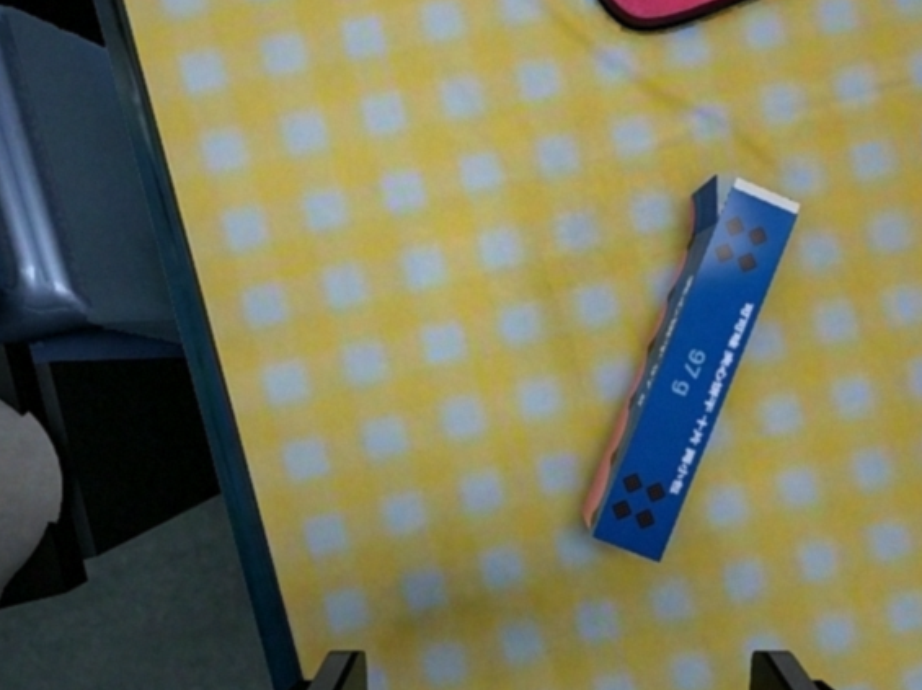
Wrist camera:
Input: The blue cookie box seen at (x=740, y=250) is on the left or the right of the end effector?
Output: Right.
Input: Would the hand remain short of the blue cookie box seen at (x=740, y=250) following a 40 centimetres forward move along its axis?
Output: No.
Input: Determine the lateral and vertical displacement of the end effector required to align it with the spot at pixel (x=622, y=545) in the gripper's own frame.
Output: Right 5.2 centimetres and down 7.3 centimetres.
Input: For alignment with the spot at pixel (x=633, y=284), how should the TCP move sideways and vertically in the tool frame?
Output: Right 6.9 centimetres and up 9.0 centimetres.
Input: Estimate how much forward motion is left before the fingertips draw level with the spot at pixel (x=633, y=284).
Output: 24.8 centimetres.
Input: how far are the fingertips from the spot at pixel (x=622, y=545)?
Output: 20.1 centimetres.
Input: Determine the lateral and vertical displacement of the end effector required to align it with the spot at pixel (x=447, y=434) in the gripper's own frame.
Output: Left 6.5 centimetres and down 1.6 centimetres.
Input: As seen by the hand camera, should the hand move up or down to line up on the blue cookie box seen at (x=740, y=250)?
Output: Up.
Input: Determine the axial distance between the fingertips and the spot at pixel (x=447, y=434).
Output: 22.9 centimetres.
